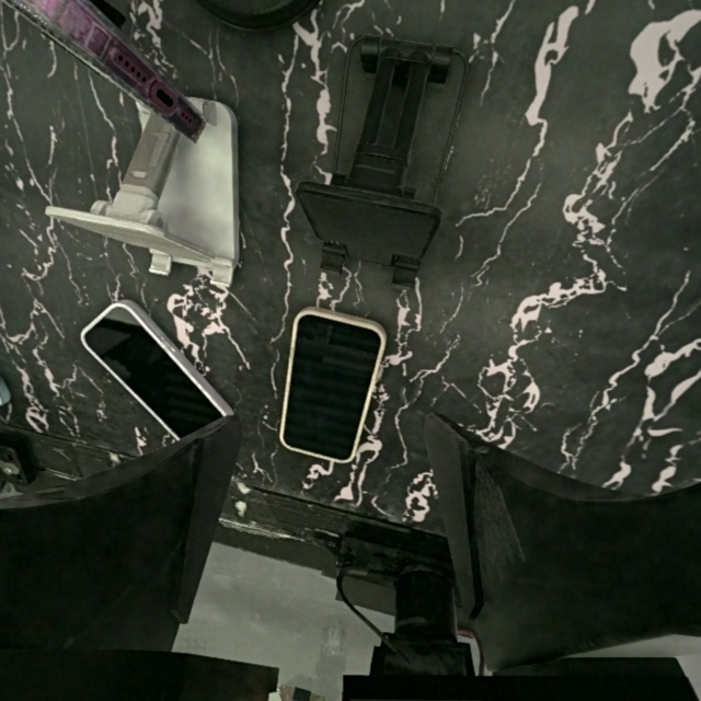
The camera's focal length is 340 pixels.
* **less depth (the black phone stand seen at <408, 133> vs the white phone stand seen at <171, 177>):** black phone stand
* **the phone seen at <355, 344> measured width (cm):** 7.5
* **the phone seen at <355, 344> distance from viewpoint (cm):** 27.7
